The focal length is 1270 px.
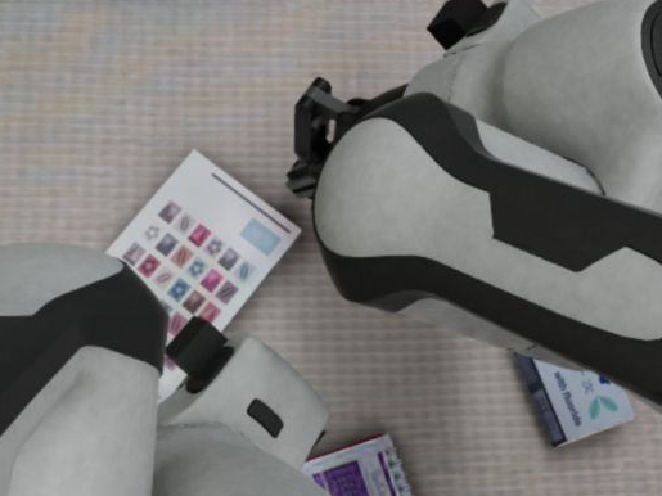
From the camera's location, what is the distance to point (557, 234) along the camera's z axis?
1.548 feet

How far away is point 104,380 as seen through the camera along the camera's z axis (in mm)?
474

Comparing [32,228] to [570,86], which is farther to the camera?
[32,228]

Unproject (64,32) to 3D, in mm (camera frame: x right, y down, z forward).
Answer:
(-192, -155, 909)

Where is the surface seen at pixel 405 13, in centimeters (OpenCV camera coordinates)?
(5.6, -17.7, 95.8)

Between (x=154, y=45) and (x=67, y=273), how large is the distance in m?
0.47

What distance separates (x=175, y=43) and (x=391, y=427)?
31.6cm

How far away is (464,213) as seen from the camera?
20.05 inches

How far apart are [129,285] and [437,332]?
16.57 inches

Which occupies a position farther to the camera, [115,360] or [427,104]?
[427,104]

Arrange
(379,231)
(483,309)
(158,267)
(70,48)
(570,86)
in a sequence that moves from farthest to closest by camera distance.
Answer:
(70,48) → (158,267) → (570,86) → (379,231) → (483,309)

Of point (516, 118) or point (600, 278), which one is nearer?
point (600, 278)

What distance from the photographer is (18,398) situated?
0.38m

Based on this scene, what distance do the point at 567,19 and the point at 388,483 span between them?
35.4 centimetres

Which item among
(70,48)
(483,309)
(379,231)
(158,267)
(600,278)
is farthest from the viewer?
(70,48)

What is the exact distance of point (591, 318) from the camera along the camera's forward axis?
0.45m

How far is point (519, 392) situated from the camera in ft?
2.90

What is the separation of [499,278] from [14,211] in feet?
1.54

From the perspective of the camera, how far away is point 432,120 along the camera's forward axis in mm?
548

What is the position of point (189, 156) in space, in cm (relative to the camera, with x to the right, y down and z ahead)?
(-9.8, -6.3, 87.6)

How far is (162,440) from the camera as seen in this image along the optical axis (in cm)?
58.7

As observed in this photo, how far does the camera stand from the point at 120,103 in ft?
2.95

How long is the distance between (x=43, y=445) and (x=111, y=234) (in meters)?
0.41
